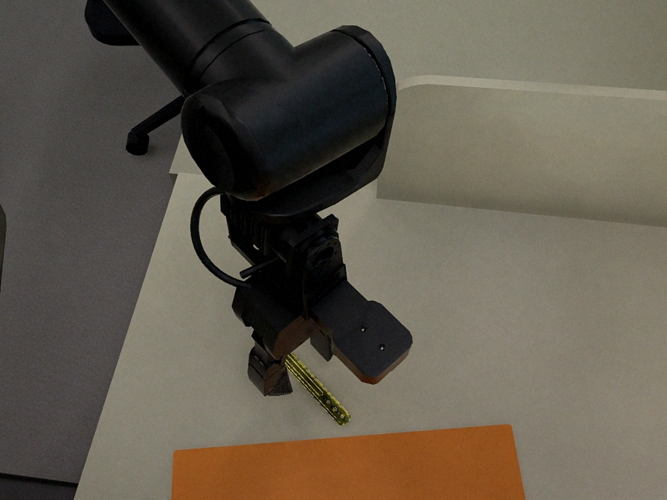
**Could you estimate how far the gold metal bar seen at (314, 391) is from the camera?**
76.2 centimetres

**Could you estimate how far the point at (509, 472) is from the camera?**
71.8 centimetres

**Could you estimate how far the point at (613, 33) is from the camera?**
101.0 centimetres

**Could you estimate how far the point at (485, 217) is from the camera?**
86.6 centimetres

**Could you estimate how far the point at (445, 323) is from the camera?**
80.0 centimetres

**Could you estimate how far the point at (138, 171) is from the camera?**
183.3 centimetres

